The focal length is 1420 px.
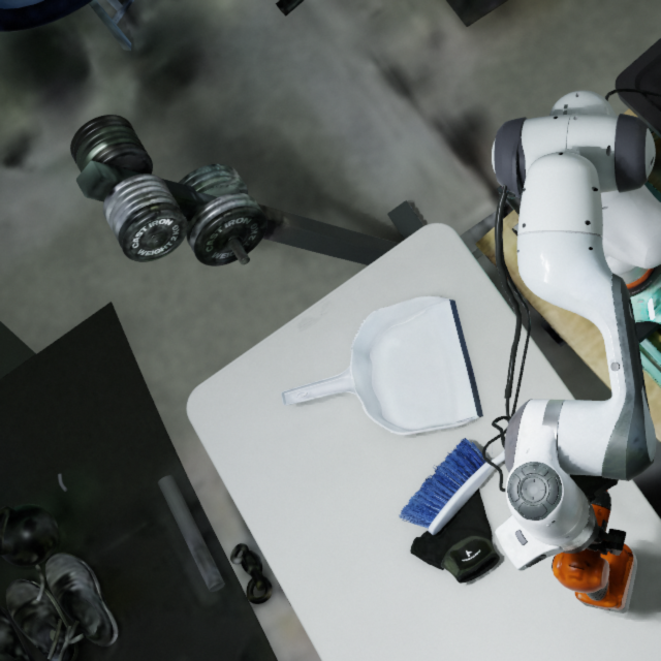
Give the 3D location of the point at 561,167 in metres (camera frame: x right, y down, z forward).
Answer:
(0.295, -0.208, 1.819)

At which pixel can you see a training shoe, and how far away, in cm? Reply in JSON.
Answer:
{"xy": [60, 571], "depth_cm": 358.0}

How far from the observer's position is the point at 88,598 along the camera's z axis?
137.89 inches

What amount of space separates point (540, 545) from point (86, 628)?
192.8 centimetres

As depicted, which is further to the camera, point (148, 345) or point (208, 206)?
point (148, 345)

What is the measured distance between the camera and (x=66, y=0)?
132.45 inches

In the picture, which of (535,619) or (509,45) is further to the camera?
(509,45)

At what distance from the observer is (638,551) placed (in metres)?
2.301

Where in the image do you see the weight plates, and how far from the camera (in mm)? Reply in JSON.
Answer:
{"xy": [224, 231], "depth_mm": 2808}

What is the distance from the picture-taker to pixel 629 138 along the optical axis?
1872 millimetres

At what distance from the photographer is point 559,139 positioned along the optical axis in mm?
1897

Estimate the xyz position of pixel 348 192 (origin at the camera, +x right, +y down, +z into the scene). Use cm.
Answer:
(4.7, -36.2, 373.6)

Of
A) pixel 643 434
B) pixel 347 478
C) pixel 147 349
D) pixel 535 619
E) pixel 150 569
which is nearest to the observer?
pixel 643 434

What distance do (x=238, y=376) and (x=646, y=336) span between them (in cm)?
75.0

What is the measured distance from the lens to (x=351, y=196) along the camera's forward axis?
372.9 cm

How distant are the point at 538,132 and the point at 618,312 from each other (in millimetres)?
282

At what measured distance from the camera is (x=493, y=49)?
3731mm

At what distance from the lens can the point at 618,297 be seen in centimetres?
179.7

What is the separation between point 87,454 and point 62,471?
0.081 meters

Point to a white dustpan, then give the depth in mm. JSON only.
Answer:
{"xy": [404, 346], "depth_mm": 2564}
